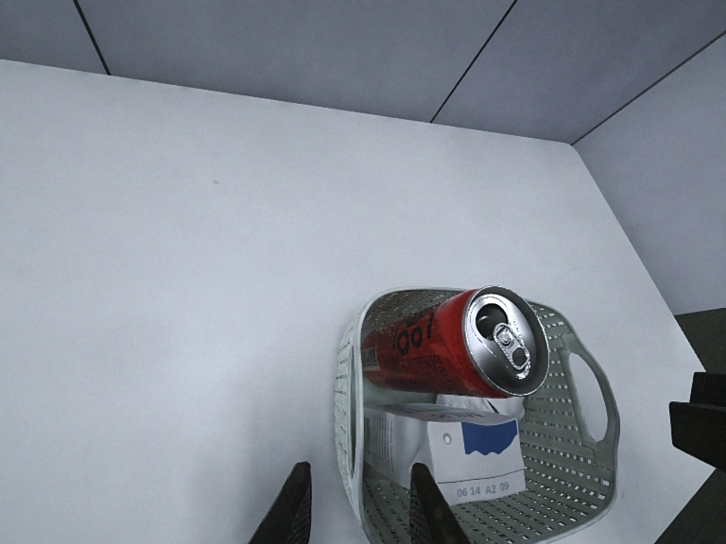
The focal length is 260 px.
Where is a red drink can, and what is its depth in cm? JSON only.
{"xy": [427, 356], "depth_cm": 14.6}
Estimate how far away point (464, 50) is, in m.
0.33
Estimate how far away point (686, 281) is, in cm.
47.3
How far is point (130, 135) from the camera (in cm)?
25.1
